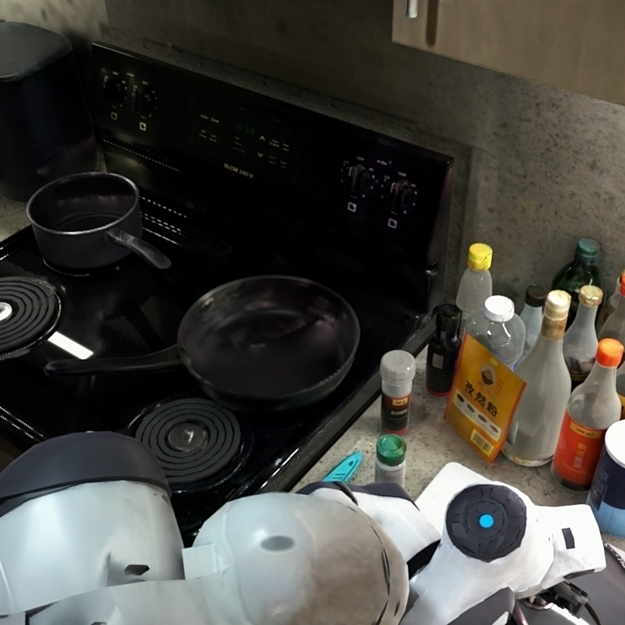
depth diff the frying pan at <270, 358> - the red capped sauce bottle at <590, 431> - 0.7 ft
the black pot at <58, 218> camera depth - 5.3 ft
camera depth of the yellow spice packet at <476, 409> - 4.0 ft
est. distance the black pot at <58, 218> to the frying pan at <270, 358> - 1.8 ft
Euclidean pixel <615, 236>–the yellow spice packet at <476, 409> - 1.1 ft
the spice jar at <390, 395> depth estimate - 4.0 ft
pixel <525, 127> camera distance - 4.0 ft
